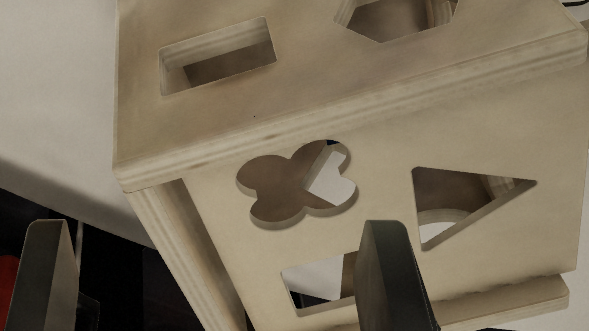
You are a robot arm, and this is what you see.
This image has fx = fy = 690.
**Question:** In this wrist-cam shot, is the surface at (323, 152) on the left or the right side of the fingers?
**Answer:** Right.

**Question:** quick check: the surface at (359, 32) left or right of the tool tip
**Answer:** The answer is right.

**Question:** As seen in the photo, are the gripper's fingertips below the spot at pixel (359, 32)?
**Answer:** Yes.

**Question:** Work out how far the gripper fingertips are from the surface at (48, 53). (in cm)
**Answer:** My estimate: 23.5 cm.

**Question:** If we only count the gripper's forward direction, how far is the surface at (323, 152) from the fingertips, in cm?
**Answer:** Looks like 17.9 cm.

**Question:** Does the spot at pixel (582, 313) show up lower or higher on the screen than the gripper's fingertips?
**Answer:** In the 2D image, the spot at pixel (582, 313) appears lower than the gripper's fingertips.

